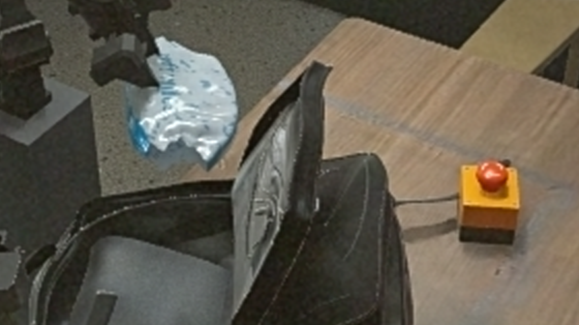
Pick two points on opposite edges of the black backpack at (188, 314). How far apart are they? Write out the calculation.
Actual size ≈ 41.0 cm
Opposite edges: (29, 314), (413, 316)
Size in the image = sqrt((413 - 29)^2 + (316 - 314)^2) = 384 px
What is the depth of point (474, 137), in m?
1.744
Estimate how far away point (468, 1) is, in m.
3.248
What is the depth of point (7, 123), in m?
1.775
